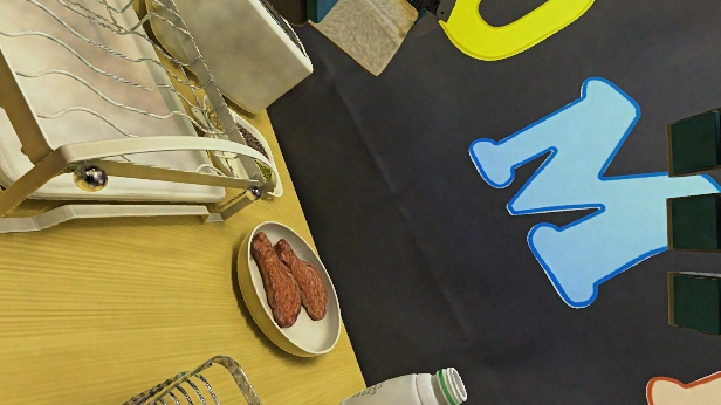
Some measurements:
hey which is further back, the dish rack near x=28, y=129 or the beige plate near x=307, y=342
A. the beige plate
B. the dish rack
A

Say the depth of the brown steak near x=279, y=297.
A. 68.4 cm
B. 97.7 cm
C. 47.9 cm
C

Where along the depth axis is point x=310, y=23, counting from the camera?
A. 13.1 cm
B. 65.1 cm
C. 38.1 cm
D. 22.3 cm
C

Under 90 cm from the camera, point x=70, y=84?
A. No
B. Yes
B

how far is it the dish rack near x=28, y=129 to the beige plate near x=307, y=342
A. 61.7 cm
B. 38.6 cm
B

